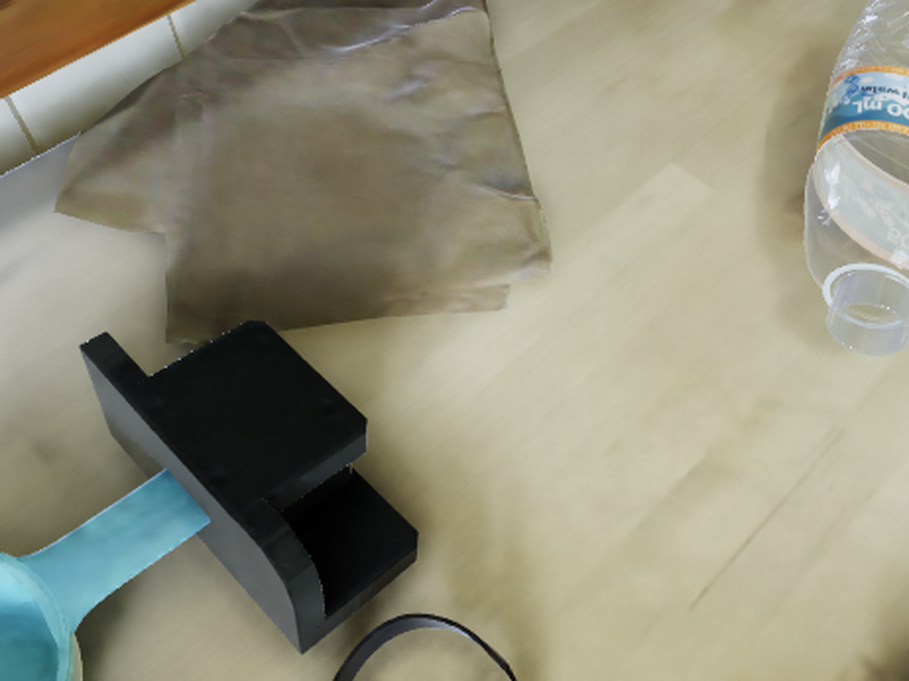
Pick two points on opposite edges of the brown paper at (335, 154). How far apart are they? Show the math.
Real size ≈ 18.5 cm
Edge pixels: (59, 185), (519, 134)
Size in pixels = √((519 - 59)² + (185 - 134)²) = 463 px
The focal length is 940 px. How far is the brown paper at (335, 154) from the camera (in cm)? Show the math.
Distance from the camera = focal length × real size / size in pixels = 940 × 18.5 / 463 = 37.6 cm
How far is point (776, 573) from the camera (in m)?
0.282
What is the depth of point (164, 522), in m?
0.256
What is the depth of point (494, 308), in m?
0.339
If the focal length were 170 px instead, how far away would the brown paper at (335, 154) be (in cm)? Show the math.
Distance from the camera = focal length × real size / size in pixels = 170 × 18.5 / 463 = 6.8 cm
